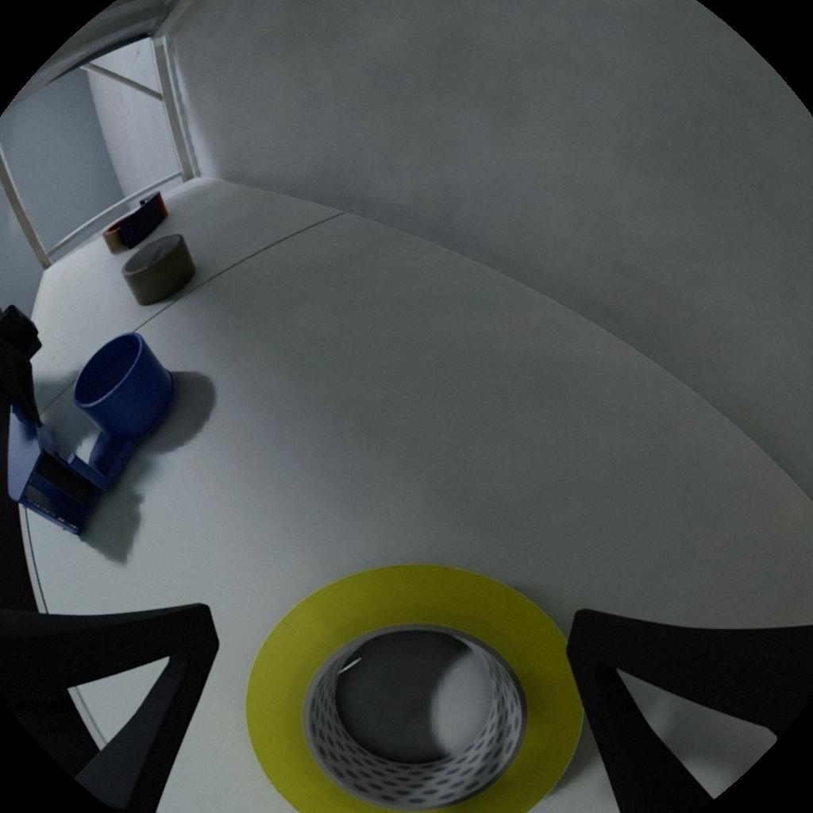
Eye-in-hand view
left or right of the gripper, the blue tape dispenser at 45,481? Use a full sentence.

To line up with the blue tape dispenser at 45,481, the gripper must shift left.

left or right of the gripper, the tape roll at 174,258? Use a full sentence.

To line up with the tape roll at 174,258, the gripper must shift left.

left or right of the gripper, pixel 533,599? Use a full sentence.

To line up with pixel 533,599, the gripper must shift right.

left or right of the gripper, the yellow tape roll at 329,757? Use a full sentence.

To line up with the yellow tape roll at 329,757, the gripper must shift left.

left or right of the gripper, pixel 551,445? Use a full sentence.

To line up with pixel 551,445, the gripper must shift right.

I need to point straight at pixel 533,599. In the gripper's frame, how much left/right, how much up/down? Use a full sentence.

To line the gripper up with pixel 533,599 in its own frame, it should move 70 mm right and 45 mm down.

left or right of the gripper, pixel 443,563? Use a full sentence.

To line up with pixel 443,563, the gripper must shift right.

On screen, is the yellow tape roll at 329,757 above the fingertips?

No.

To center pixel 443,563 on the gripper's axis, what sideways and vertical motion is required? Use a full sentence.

The sideways and vertical offset from the gripper's axis to pixel 443,563 is 23 mm right and 27 mm down.

